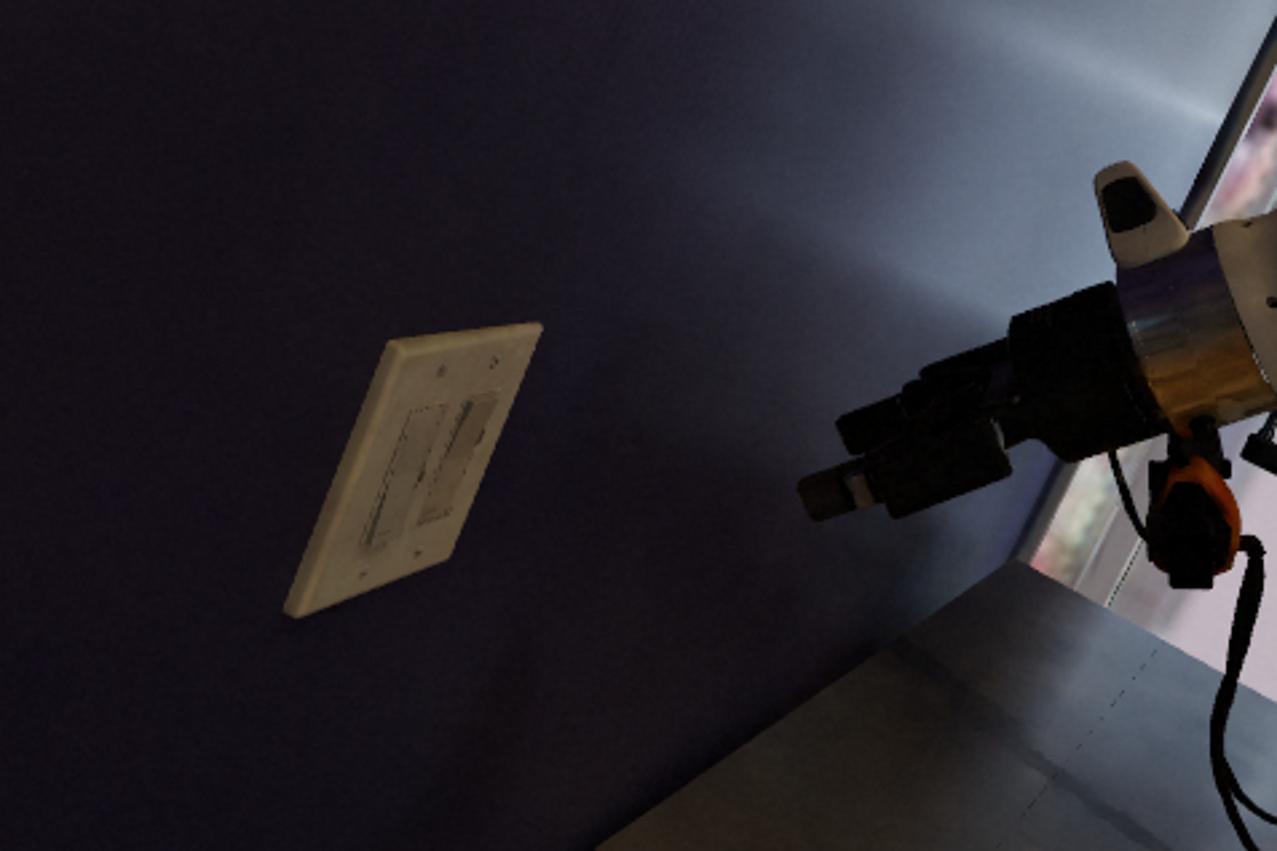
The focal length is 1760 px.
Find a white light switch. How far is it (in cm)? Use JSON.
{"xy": [362, 475], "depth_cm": 70.6}
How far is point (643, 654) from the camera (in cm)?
120.6
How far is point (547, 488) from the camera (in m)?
0.91
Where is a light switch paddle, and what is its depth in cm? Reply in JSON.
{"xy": [437, 499], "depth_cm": 78.3}
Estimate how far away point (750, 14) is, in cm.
85.2
